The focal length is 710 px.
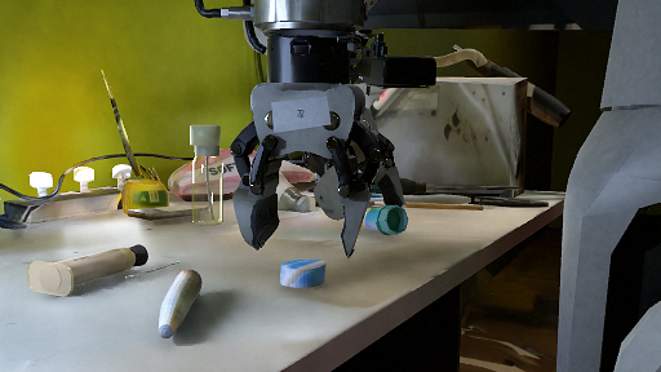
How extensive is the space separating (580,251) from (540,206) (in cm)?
47.6

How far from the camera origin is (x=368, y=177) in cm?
48.7

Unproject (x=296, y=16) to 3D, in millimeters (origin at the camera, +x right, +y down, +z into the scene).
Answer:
(-22, -108, 452)

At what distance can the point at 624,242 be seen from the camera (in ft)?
1.408

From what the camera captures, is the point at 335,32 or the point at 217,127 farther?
the point at 217,127

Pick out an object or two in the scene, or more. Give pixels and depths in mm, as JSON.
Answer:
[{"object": "bottle cap", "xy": [205, 134], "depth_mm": 708}, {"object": "beige flux syringe", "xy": [102, 262], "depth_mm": 495}, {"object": "rounded yellow container", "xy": [140, 194], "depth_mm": 800}]

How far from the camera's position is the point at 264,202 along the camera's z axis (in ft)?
1.648

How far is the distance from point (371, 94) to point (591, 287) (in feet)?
2.218

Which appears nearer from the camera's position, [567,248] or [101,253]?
[567,248]

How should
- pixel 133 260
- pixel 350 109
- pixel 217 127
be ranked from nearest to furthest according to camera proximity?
1. pixel 350 109
2. pixel 133 260
3. pixel 217 127

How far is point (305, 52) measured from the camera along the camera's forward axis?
1.521ft

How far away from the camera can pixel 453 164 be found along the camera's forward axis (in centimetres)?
100.1

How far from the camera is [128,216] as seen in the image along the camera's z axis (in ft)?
2.530

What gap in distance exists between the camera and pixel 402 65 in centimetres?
66.3

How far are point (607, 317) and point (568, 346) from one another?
0.096 ft

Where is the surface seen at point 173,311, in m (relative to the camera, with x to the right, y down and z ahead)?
(-0.086, 0.069, 0.393)

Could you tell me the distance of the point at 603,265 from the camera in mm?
411

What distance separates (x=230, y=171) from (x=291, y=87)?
0.477m
